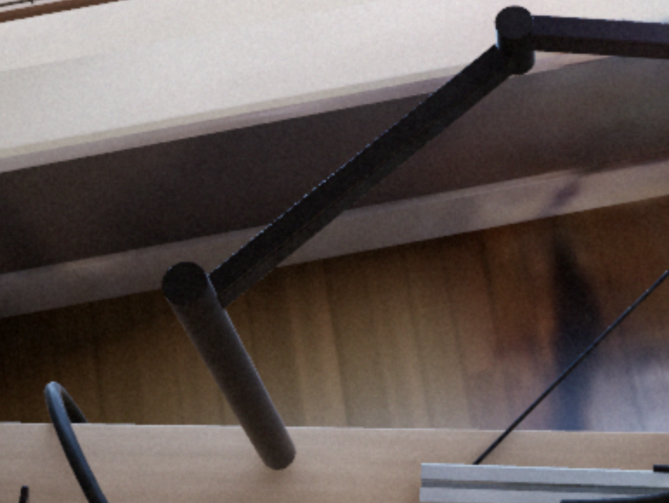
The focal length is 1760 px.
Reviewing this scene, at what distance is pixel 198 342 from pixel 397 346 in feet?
3.82

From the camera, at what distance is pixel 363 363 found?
8.171 feet

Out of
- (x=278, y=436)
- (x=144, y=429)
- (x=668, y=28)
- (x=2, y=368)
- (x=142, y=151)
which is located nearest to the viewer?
(x=668, y=28)

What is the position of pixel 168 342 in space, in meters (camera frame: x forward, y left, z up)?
(2.541, 0.236, -0.130)

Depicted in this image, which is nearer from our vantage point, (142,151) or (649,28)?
(649,28)

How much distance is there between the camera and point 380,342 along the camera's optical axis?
249.9 cm

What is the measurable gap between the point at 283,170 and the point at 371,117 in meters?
0.17

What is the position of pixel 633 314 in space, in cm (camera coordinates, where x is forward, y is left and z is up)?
(246.6, -42.0, -8.9)

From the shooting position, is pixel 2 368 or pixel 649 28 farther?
pixel 2 368

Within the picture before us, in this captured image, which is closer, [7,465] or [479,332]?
[7,465]

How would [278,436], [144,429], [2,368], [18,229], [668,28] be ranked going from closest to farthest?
[668,28] < [278,436] < [144,429] < [18,229] < [2,368]

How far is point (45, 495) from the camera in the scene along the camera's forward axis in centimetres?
168.5

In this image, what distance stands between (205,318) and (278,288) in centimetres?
125.0

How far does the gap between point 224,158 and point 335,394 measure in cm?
41.1

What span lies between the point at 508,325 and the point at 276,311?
0.33 metres

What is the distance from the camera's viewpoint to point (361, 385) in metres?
2.48

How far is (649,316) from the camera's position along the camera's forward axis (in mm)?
2462

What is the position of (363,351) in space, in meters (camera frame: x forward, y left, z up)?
(2.497, -0.040, -0.141)

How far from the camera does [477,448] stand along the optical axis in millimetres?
1648

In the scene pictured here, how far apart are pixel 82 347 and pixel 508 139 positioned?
27.41 inches

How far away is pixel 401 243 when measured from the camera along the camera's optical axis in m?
2.55

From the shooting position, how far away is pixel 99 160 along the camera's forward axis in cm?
221.8

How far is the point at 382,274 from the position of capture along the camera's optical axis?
8.330 feet
